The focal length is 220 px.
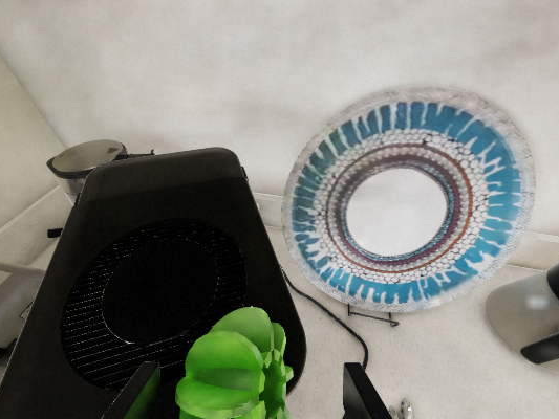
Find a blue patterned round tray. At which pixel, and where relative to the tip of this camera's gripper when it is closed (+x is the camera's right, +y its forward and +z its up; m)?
(432, 222), offset (0.296, 0.329, 0.053)

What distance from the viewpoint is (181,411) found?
0.094m

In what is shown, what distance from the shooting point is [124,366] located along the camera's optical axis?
0.396 ft

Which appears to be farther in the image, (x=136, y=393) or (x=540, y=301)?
(x=540, y=301)

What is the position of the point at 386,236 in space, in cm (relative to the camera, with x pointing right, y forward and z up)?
(20.6, 45.7, -5.2)

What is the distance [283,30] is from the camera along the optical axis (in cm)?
34.3

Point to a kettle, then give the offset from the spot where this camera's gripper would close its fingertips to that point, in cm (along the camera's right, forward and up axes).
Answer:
[557,314], offset (45.5, 28.1, -9.1)

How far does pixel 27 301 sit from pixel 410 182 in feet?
2.061

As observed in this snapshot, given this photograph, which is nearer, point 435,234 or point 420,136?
point 420,136

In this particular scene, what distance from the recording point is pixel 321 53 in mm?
358

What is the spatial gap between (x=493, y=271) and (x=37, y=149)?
1.023m

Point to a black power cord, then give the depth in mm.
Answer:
(364,345), 430 mm

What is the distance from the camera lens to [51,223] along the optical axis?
548 mm

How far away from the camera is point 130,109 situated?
465mm

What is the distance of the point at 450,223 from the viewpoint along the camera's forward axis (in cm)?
44.0

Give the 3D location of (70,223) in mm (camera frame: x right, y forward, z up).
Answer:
(-184, 184, -12)

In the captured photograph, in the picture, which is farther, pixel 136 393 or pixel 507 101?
pixel 507 101

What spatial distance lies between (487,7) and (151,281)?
0.491 metres

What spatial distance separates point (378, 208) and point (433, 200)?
0.310 ft

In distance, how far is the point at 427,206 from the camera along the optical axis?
434 mm
